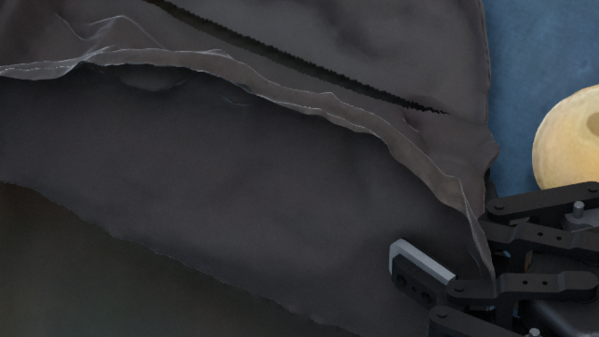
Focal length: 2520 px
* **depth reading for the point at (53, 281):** 1.39 metres
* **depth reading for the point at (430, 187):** 1.14 metres
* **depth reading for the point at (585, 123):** 1.34 metres
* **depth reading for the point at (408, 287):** 1.17 metres
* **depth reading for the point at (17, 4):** 1.36 metres
